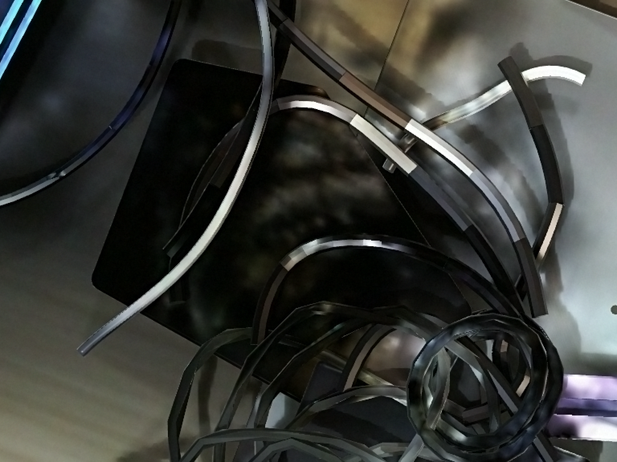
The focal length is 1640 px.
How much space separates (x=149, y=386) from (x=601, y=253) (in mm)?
234

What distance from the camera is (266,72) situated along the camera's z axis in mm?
766

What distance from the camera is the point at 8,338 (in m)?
0.836

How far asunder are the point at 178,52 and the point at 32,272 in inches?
5.32

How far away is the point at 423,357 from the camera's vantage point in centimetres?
75.9

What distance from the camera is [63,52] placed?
854mm

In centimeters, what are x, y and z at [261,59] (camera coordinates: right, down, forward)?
(-2.4, -8.8, 84.5)

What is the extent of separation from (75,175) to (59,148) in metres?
0.017

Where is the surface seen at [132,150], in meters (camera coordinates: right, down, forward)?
(-0.090, -0.041, 0.844)

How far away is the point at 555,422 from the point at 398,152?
0.488 ft

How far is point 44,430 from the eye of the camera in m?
0.828

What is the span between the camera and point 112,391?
2.715ft

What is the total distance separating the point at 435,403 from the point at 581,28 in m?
0.207

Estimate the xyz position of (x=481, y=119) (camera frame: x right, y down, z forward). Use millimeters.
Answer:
(86, -56, 818)

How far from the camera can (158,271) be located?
0.803 metres

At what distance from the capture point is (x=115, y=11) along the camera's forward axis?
0.855 meters

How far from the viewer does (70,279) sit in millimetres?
837

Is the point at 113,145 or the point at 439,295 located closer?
the point at 439,295

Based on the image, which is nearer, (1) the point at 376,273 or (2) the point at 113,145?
(1) the point at 376,273

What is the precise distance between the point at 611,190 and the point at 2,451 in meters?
0.331
